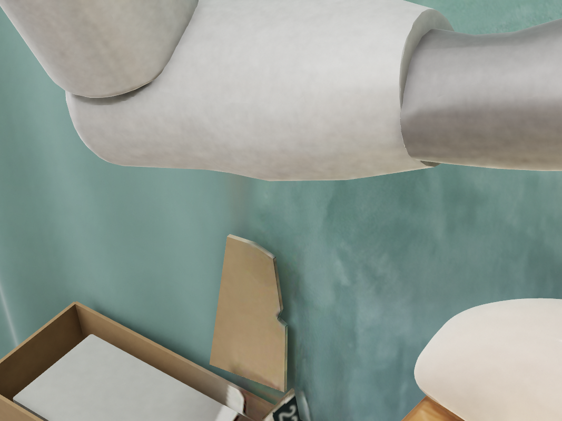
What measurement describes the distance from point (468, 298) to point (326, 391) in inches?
9.91

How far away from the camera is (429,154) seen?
1.932ft

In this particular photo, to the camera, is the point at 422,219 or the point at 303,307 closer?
the point at 422,219

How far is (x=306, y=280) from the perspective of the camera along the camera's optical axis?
115.0cm

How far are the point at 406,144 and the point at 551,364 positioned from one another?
0.610 ft

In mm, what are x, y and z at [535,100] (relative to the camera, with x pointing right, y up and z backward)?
(105, 46, -552)

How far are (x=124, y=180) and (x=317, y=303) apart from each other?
234 mm

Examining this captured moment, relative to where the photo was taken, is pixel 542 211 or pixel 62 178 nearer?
pixel 542 211

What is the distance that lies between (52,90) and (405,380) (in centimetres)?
42.6

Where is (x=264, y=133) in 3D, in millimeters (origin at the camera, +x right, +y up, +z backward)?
(-7, 35, -612)

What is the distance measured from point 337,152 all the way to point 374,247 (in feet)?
1.472

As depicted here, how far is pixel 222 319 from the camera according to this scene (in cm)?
122.9

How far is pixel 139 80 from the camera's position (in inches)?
24.98

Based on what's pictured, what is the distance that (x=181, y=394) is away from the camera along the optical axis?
51.71 inches

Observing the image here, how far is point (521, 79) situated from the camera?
555 millimetres

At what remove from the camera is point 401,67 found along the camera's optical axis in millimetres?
581

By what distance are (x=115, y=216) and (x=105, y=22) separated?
0.702 meters

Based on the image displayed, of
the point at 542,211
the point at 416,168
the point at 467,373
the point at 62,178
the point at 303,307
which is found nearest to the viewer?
the point at 416,168

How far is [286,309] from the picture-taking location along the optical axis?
3.937ft

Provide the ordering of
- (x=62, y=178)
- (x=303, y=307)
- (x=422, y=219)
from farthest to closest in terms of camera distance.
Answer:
1. (x=62, y=178)
2. (x=303, y=307)
3. (x=422, y=219)

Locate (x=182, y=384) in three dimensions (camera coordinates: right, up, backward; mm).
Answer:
(-97, -173, -1324)

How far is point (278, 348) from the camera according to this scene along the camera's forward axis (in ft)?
3.919

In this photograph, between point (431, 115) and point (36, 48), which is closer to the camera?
point (431, 115)
